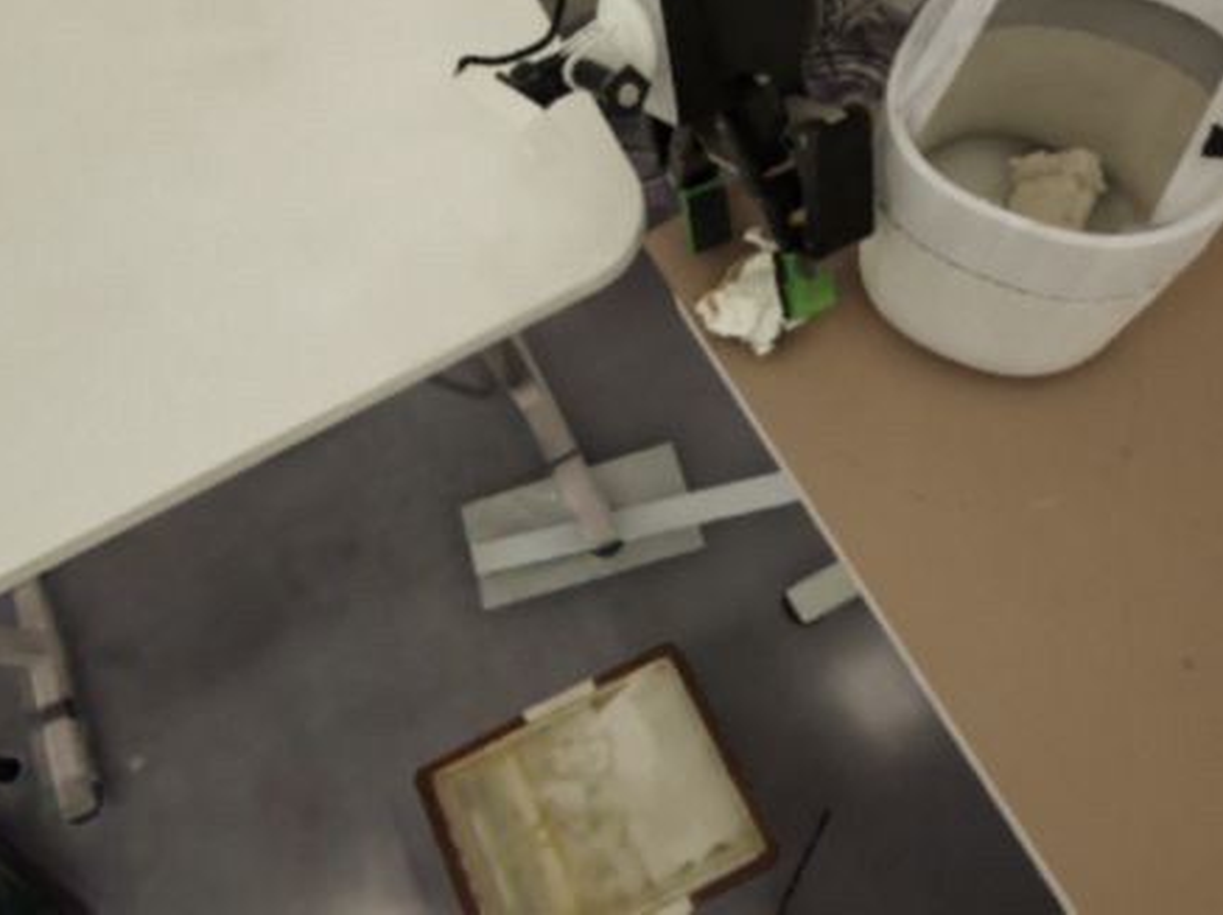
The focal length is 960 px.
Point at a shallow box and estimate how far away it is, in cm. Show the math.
Location: (533, 838)
Opposite edges: (453, 887), (729, 749)
Span in pixels = √((729 − 453)² + (887 − 749)²) = 309 px
Real span ≈ 35.6 cm
Depth = focal length × real span ÷ span in pixels = 960 × 35.6 ÷ 309 = 110.6 cm
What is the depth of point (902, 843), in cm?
117.9
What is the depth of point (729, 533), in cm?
135.2
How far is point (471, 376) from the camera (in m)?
1.52
